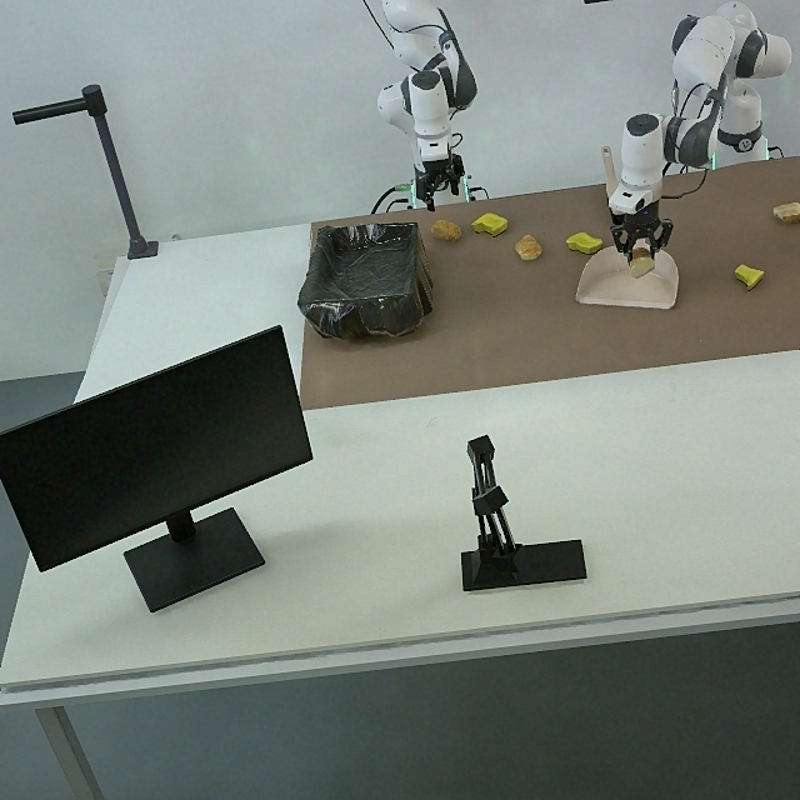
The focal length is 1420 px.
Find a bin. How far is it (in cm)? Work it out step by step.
Pixel: (379, 279)
Edges: (303, 284), (431, 277)
Span in pixels = sqrt((431 - 303)^2 + (284 - 277)^2) = 128 px
Actual span: about 30.5 cm
Depth = focal length * actual span / span in pixels = 1420 * 30.5 / 128 = 338.4 cm
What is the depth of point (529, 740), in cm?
327.9
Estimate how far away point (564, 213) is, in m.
3.626
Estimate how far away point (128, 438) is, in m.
2.561
